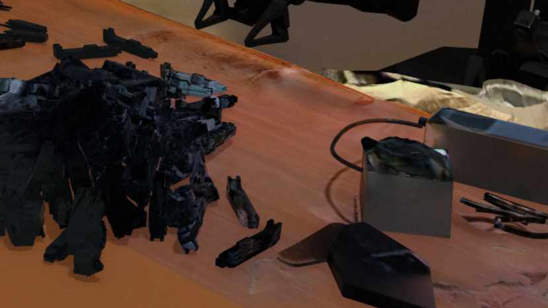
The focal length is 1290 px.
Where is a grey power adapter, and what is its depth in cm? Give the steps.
Pixel: (486, 166)
Edge pixels: (486, 189), (502, 120)
Size in the image = sqrt((502 - 486)^2 + (189 - 120)^2) = 71 px
Physical size ≈ 6.9 cm
Distance from the camera = focal length * physical size / size in the image = 1290 * 6.9 / 71 = 125.4 cm
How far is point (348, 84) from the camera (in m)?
1.439
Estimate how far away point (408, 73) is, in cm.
252.4
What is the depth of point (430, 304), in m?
0.970
